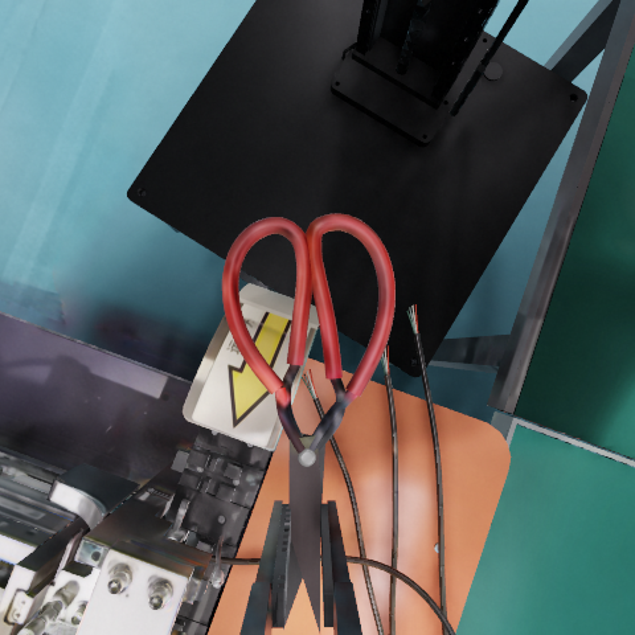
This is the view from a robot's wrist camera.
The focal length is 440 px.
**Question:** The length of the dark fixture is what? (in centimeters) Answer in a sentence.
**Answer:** It's 5.7 centimeters long.

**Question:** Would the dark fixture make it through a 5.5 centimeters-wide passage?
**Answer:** yes

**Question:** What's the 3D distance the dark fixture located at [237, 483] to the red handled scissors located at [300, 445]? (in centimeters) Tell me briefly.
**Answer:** Close to 11.8 centimeters.

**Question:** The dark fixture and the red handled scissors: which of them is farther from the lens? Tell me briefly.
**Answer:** The dark fixture, by depth.

